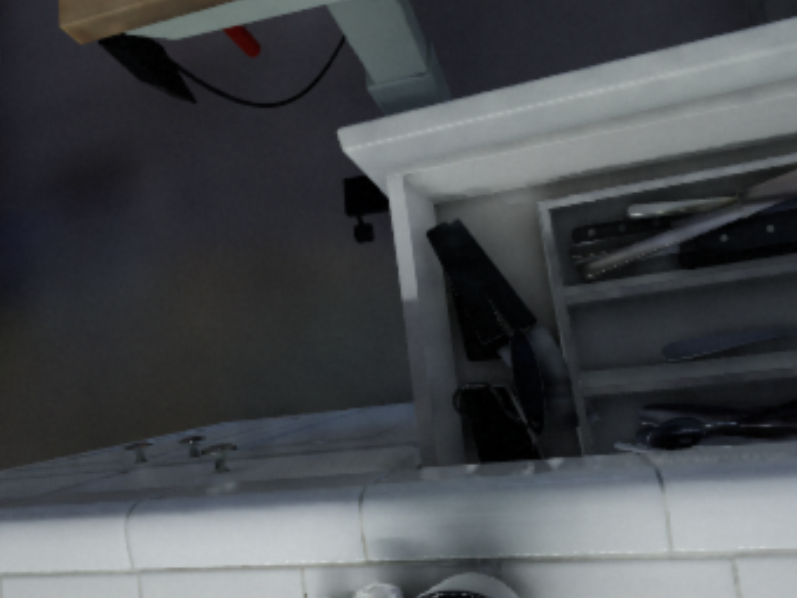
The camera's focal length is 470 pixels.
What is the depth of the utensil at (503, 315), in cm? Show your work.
Real span: about 19.7 cm
Edge pixels: (452, 223), (568, 431)
Apparent span = sqrt((568 - 452)^2 + (431 - 223)^2) = 238 px
Distance from the camera = focal length * real span / apparent span = 470 * 19.7 / 238 = 38.9 cm
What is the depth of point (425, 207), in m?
0.426
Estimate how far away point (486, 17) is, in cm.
121.5
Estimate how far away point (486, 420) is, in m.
0.410
